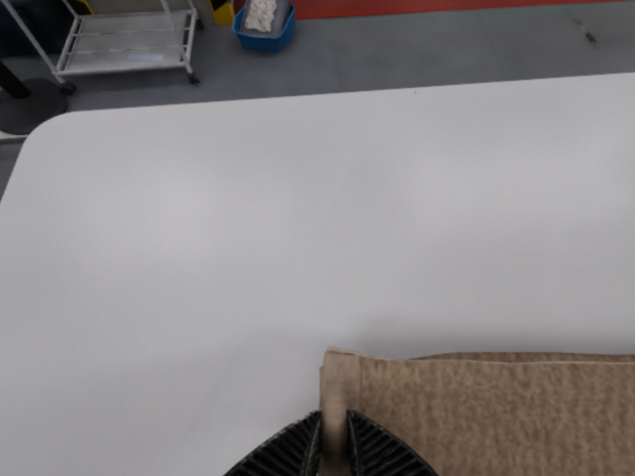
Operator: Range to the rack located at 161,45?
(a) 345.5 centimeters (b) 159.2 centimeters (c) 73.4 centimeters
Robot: b
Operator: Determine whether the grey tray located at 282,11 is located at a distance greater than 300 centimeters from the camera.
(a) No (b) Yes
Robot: a
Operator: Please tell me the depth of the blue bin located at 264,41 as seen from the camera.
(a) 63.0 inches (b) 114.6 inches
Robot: a
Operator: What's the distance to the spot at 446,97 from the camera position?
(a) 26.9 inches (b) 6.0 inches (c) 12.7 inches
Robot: c
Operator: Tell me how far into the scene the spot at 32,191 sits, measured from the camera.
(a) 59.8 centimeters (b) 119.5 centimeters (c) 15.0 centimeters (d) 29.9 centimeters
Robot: d
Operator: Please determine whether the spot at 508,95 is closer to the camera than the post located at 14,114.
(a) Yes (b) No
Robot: a
